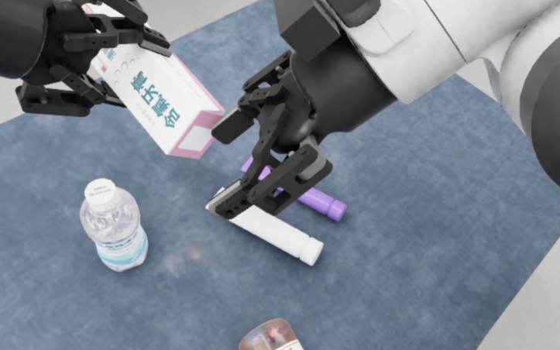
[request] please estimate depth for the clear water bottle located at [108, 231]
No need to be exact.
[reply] 46 cm or so.
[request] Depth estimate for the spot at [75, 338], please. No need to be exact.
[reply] It's about 51 cm away.
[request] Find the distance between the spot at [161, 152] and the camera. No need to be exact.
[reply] It's about 67 cm away.
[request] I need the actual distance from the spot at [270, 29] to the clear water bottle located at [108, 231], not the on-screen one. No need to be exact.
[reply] About 56 cm, straight-line.
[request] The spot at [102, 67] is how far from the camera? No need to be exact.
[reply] 43 cm.
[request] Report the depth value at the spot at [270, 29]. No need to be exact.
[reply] 86 cm or so.
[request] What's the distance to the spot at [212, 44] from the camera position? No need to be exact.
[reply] Maybe 82 cm.
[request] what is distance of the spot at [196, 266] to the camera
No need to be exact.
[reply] I'd estimate 58 cm.
